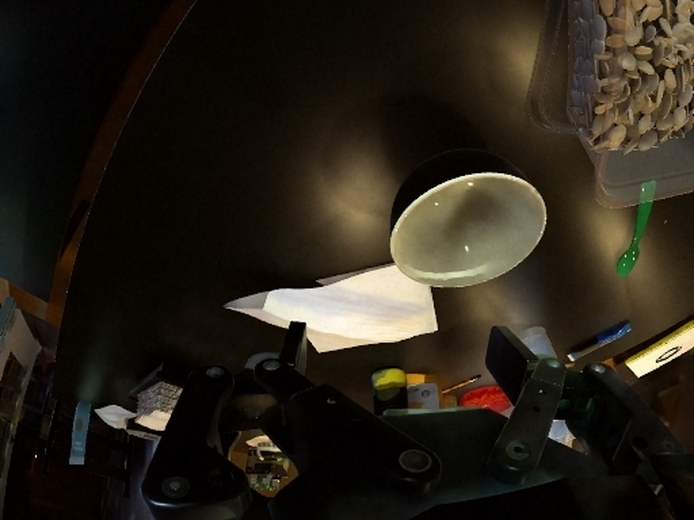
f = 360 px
How much distance separates the camera from the clear lid at (552,99), in inches?
8.0 inches.
For this image, determine the depth of the bowl at (453,228). Report lengths in inches.
11.2 inches.
Point (126,306) from the white napkin at (340,309), distance, in inches?
11.1 inches.
Quick one: depth of the white napkin at (340,309), in inches?
15.2 inches.
Which of the two, point (275,71) or point (126,306), is further from the camera?
Point (126,306).
Tell me which of point (290,165) and point (86,266) sits nearer to the lens.
Point (290,165).
So is point (410,244) further from the camera than 5 inches, would you say? Yes or no?
Yes.
